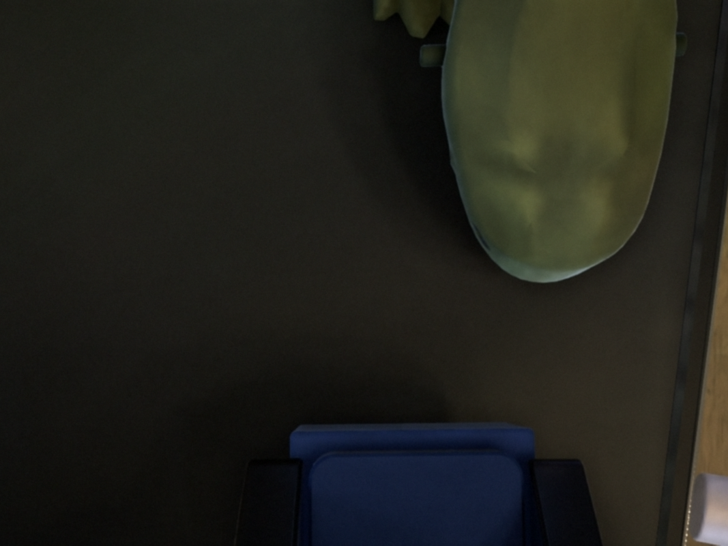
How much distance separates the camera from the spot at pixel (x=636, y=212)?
Relative to the camera, the spot at pixel (x=636, y=212) sits at a depth of 12.0 centimetres.
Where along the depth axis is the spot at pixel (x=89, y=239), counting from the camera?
The depth at the spot at pixel (x=89, y=239) is 15.5 centimetres.
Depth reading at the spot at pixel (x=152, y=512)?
The estimated depth of the spot at pixel (x=152, y=512) from the camera is 14.9 centimetres.
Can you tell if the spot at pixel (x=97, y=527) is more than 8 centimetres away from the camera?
yes
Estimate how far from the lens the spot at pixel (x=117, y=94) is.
In camera coordinates, the spot at pixel (x=117, y=94) has a depth of 15.8 centimetres.
